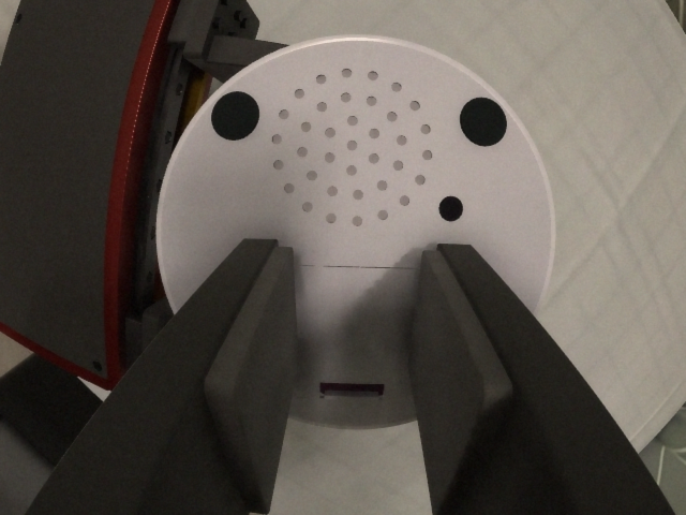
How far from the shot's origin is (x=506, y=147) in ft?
0.20

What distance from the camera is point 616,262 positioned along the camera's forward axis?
21.4 centimetres

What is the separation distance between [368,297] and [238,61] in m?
0.07

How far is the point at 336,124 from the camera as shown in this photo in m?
0.06

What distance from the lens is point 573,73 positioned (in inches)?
7.14

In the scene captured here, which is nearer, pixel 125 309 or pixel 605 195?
pixel 125 309

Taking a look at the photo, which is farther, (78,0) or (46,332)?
(46,332)

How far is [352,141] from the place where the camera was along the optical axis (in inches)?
2.50

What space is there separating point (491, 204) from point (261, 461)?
0.195 ft

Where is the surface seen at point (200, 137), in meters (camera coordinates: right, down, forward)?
(-0.028, -0.024, 0.063)

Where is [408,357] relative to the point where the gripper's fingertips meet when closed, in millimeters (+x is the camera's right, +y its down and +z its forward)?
(11, 10, 3)

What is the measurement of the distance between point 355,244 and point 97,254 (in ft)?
0.27

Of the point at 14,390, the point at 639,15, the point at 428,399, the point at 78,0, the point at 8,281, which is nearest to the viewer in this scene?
the point at 428,399

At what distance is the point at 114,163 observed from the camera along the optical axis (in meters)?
0.08

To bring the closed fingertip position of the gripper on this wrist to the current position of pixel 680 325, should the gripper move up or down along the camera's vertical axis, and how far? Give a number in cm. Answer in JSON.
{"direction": "down", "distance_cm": 5.7}

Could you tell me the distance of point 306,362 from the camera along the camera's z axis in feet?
0.24

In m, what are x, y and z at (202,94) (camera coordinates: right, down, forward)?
(-0.047, -0.054, 0.103)

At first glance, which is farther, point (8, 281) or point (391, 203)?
point (8, 281)

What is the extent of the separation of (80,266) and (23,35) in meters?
0.09

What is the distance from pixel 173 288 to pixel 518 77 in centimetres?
22.0

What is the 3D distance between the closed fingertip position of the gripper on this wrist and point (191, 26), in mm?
88

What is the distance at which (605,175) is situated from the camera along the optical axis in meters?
0.20

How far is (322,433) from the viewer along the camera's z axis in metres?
0.24

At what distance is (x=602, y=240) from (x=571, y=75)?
11.9cm

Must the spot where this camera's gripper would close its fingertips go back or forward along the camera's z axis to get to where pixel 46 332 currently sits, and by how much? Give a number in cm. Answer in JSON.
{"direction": "forward", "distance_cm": 3.0}

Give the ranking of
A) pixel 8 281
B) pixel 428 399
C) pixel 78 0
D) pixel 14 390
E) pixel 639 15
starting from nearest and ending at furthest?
1. pixel 428 399
2. pixel 78 0
3. pixel 8 281
4. pixel 639 15
5. pixel 14 390

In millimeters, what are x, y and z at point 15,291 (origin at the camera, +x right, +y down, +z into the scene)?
(-127, 13, 95)
